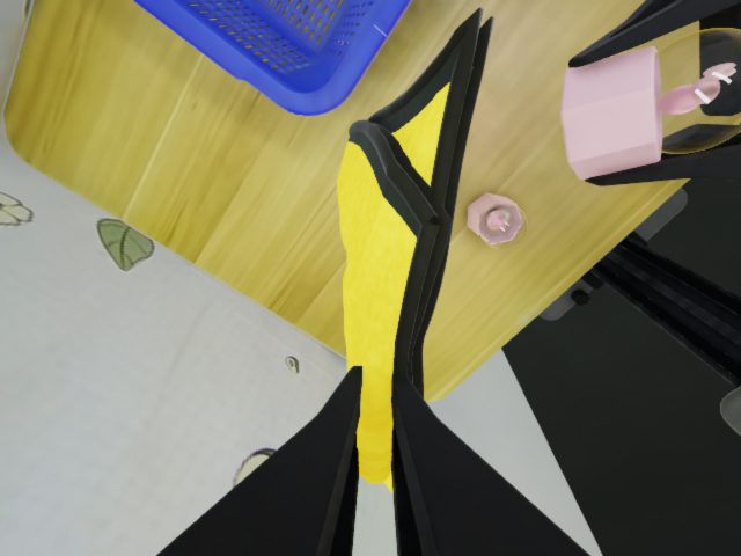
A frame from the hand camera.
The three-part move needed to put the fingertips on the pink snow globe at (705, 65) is 112 mm right, 89 mm up and 59 mm forward.
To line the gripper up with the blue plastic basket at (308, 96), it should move 48 mm left and 81 mm up.
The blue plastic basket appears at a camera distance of 253 mm.
